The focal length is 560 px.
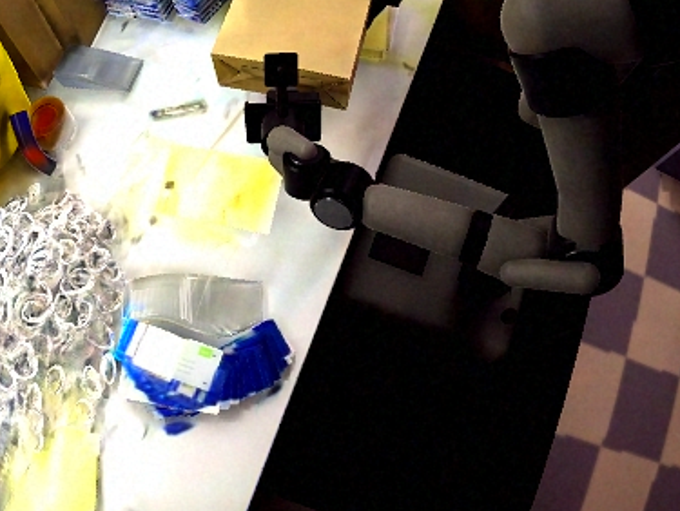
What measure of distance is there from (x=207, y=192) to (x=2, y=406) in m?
0.486

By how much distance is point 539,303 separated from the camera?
1.633 meters

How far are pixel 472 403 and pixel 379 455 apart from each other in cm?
30.7

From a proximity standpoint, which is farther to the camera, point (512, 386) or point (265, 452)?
point (512, 386)

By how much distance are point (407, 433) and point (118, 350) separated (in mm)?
944

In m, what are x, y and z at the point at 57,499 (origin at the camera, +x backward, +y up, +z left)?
(-0.749, -0.382, 0.454)

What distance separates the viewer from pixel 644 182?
179.5cm

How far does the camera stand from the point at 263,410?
82.1 cm

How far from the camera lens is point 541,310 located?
5.335 ft

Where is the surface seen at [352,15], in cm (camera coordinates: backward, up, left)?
(-82.2, 37.8, -2.1)

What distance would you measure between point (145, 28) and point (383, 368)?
1.076 meters

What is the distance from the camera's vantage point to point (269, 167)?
3.083ft

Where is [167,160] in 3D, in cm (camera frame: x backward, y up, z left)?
(-93.5, 17.0, 29.9)

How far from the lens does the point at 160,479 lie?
0.778 m

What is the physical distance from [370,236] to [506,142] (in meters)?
0.673

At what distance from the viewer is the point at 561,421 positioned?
152.9cm

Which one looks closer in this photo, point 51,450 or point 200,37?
point 51,450

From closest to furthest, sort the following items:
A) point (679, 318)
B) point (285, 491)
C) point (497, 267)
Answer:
point (497, 267)
point (285, 491)
point (679, 318)

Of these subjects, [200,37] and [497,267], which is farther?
[200,37]

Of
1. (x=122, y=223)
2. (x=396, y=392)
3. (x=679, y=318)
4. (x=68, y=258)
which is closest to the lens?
(x=68, y=258)

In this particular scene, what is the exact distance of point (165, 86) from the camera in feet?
3.224

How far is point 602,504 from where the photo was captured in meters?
1.457

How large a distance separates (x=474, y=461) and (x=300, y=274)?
92.7 cm
